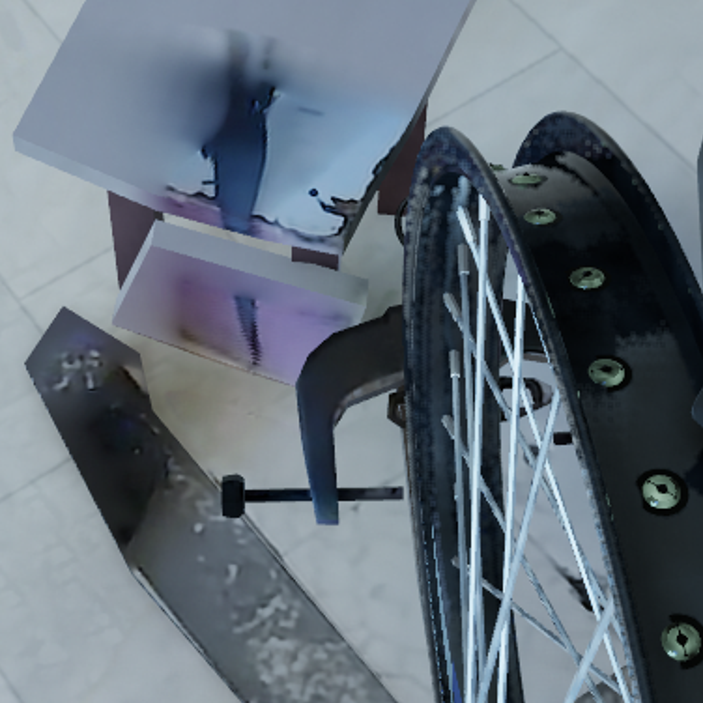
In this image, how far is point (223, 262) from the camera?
1098mm

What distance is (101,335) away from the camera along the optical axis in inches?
48.18

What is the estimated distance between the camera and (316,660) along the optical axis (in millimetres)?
1096

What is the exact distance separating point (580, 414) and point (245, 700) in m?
0.718

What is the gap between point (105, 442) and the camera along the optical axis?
1.178m

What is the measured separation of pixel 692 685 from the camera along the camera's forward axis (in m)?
0.386

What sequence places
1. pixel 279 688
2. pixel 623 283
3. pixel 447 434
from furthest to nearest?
pixel 279 688 > pixel 447 434 > pixel 623 283

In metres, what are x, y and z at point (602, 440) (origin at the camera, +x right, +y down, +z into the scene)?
(0.056, 0.020, 0.413)

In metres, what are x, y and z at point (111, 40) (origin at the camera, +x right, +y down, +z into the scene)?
(-0.143, -0.186, 1.084)

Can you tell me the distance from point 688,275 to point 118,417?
0.797 m

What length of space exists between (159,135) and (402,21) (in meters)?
0.168

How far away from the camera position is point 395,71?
1.075 m

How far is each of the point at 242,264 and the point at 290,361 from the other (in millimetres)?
71

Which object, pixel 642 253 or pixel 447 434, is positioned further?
pixel 447 434

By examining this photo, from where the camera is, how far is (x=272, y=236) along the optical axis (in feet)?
3.329

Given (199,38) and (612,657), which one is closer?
(612,657)

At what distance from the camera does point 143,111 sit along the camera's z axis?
105.3 cm

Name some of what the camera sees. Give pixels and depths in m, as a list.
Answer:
- grey topped low stool (249, 6): 1.103 m
